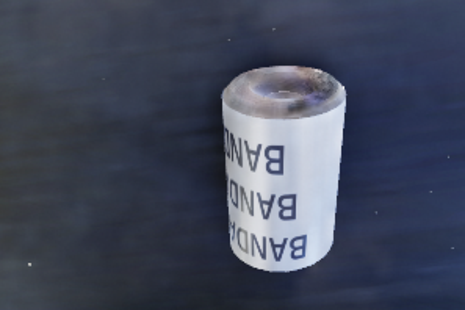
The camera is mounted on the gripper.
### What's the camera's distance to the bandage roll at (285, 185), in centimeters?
It's about 17.1 cm away.

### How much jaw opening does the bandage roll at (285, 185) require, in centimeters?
Looks like 4.5 cm.

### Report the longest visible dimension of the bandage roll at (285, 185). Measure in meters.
0.083 m or so.

